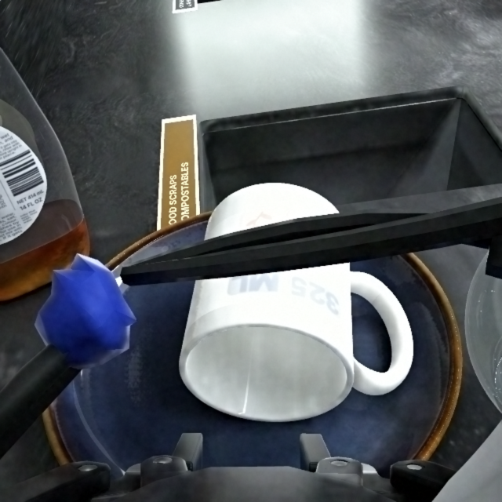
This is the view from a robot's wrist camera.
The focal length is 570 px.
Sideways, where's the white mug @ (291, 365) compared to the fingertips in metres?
Right: 0.022 m
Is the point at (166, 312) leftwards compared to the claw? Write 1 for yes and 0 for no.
1
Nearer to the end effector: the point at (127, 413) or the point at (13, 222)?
The point at (127, 413)
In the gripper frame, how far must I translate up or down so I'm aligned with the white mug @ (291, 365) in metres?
Up: 0.020 m
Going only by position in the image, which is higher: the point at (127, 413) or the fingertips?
The point at (127, 413)
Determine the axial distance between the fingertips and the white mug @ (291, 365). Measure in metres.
0.112 m
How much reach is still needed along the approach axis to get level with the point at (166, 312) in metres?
0.155 m
